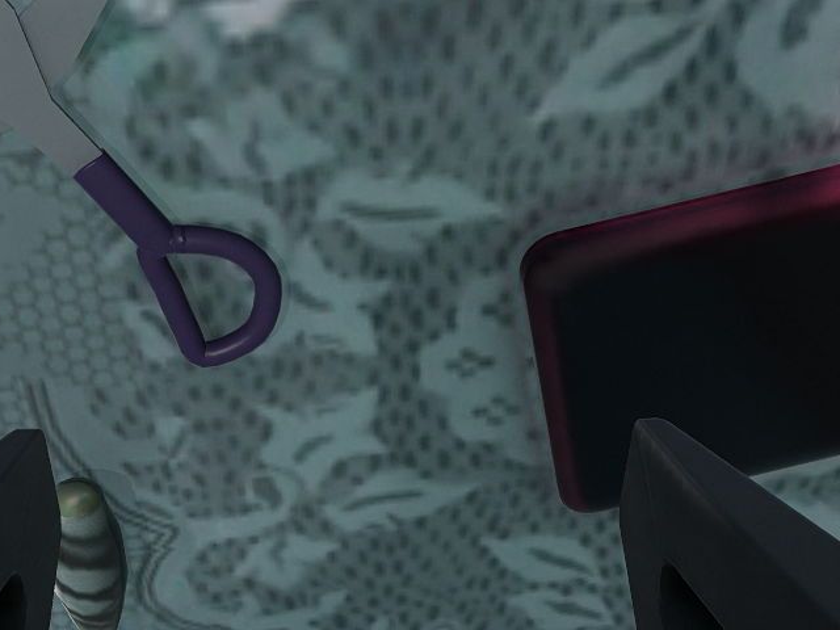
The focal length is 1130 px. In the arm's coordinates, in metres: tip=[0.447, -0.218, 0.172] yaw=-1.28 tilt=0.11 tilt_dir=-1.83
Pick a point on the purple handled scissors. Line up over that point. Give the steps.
Purple handled scissors: at (11, 70)
Spot straight below the gripper: (277, 45)
Error right in the image ≈ -0.046 m
Error up in the image ≈ -0.001 m
Image right, in the arm's axes = (cos(yaw), sin(yaw)) = (cos(-1.28), sin(-1.28)) = (0.287, -0.958)
Image up, in the arm's axes = (-sin(yaw), cos(yaw)) = (0.958, 0.287)
Move = error right × image right + error up × image up = -0.046 × (0.287, -0.958) + (-0.001) × (0.958, 0.287) = (-0.014, 0.044) m
New position = tip + move = (0.447, -0.218) + (-0.014, 0.044) = (0.433, -0.174) m
Distance to move = √((-0.014)² + 0.044²) = 0.046 m
Lined up before the move (within 0.02 m)? 0.046 ≥ 0.02, so no
